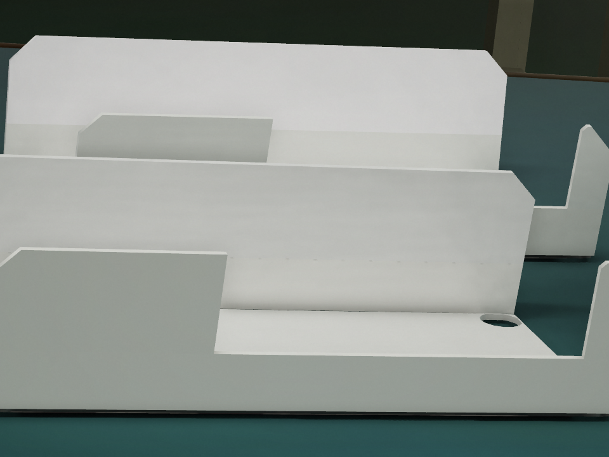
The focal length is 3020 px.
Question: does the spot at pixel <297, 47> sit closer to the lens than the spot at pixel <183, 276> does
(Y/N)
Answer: N.

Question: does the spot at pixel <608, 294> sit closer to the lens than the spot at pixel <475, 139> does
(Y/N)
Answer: Y.

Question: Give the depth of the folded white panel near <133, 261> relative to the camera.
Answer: 43.2 centimetres.

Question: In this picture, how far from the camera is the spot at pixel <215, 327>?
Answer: 44.0 centimetres.

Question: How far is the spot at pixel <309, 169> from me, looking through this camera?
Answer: 48.7 centimetres.

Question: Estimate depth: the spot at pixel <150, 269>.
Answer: 43.4 centimetres.

